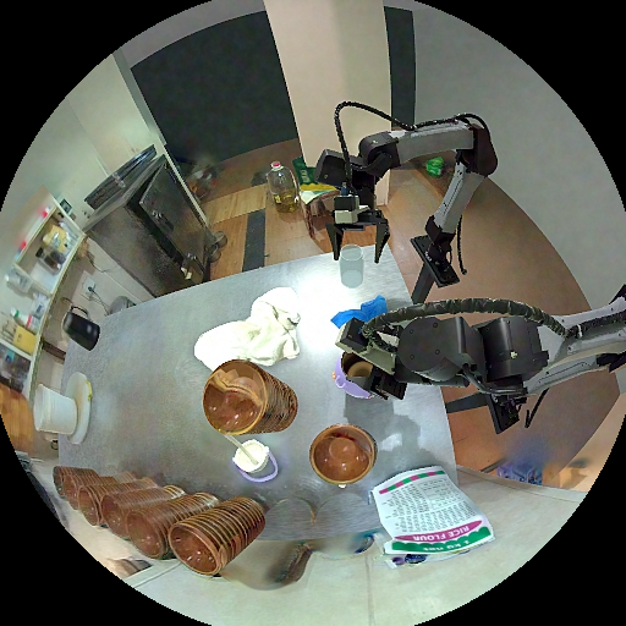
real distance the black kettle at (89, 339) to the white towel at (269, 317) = 97 centimeters
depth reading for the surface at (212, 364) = 60 centimeters
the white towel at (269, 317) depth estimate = 63 centimeters
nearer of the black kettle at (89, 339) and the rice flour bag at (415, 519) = The rice flour bag
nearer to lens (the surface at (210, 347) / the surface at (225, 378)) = The surface at (225, 378)
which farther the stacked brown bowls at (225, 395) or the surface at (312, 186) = The surface at (312, 186)
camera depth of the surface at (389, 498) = 33 centimeters
